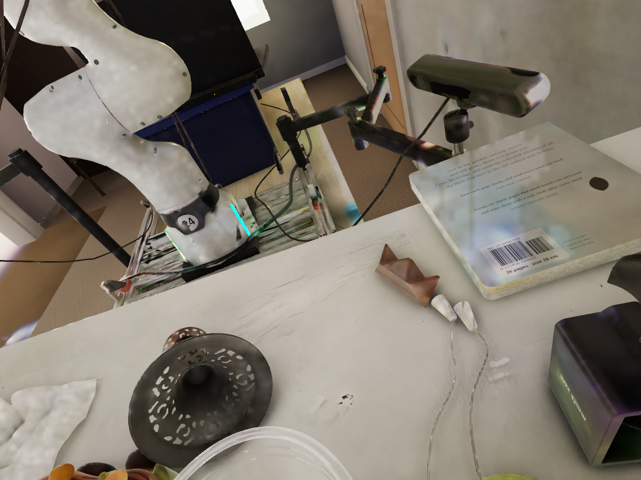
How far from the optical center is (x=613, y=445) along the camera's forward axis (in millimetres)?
186

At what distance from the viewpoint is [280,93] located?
1.54 m

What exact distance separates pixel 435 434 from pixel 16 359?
0.48 m

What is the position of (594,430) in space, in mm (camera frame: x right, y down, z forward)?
(128, 89, 166)

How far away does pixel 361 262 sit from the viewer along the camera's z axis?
0.35 meters

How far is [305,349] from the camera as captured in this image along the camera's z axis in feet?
0.98

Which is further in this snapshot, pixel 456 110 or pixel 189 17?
pixel 189 17

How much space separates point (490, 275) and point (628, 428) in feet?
0.38

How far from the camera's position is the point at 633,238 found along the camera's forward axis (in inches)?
9.99

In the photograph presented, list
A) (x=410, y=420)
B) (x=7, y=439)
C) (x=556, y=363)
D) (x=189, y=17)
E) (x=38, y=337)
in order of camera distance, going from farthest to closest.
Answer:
(x=189, y=17) → (x=38, y=337) → (x=7, y=439) → (x=410, y=420) → (x=556, y=363)

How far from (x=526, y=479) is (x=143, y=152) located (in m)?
0.64

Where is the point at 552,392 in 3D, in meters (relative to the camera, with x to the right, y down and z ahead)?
(0.141, 0.093, 0.217)

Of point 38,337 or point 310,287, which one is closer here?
point 310,287

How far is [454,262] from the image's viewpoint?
0.31 m

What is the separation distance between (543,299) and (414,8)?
1555mm

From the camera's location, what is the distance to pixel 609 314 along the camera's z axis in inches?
6.66

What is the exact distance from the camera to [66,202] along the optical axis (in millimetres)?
831

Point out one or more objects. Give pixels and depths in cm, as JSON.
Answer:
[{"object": "blind cord", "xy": [442, 308], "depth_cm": 27.3}, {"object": "book", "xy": [570, 200], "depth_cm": 29.8}, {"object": "dark metal candle holder", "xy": [201, 387], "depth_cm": 27.5}]
